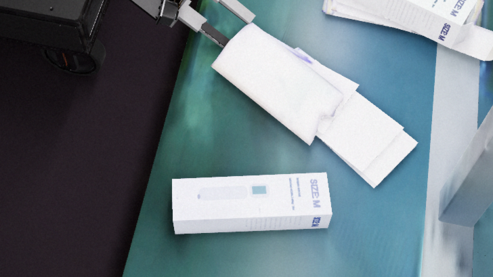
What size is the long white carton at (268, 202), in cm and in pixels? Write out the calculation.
Actual span ≈ 17.4 cm
Edge pixels: (172, 206), (330, 200)
Apparent span = √((330 − 172)² + (206 − 200)²) = 158 px
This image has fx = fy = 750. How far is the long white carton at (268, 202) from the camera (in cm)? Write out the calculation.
Distance from the camera = focal length × actual span ÷ apparent span = 750 × 17.4 ÷ 158 = 82.6 cm
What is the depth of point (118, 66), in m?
1.86
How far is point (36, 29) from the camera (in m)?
1.54
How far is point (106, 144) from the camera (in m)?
1.75
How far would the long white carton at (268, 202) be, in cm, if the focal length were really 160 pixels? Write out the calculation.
Distance from the camera = focal length × actual span ÷ apparent span = 160 × 17.4 ÷ 158 = 17.6 cm
